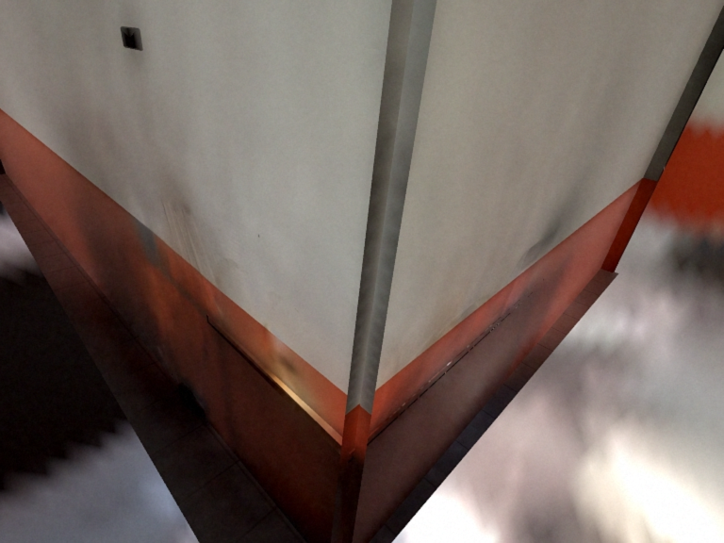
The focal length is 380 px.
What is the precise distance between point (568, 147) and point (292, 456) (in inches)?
60.02

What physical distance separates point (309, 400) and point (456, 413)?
3.122 ft

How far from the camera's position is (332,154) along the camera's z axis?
763 millimetres

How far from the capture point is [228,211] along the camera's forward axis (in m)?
1.130

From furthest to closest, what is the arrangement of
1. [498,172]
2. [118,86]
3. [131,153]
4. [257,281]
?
[131,153] > [118,86] > [257,281] > [498,172]

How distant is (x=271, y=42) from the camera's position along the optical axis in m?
0.785

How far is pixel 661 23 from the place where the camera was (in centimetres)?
170.9

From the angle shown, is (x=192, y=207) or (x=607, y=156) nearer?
(x=192, y=207)

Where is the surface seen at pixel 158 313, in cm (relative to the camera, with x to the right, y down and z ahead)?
(-106.3, 21.9, 200.3)

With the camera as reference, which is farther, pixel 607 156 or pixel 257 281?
pixel 607 156

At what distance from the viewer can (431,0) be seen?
0.538m

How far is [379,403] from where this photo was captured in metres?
1.070

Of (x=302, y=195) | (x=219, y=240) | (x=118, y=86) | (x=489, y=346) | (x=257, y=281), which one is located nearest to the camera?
(x=302, y=195)

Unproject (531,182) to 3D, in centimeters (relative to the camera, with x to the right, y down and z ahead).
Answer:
(56.0, -29.5, 126.7)

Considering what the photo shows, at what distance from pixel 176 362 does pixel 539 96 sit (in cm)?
204.6

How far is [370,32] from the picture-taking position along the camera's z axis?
0.620 metres

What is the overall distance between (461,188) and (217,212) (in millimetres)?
736

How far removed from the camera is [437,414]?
62.17 inches

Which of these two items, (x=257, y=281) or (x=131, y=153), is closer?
(x=257, y=281)

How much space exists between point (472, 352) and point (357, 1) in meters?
1.327

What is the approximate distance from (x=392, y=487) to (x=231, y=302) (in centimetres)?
96.6

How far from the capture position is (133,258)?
6.580ft

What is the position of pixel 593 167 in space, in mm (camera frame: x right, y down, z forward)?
(1129, -508, 1868)
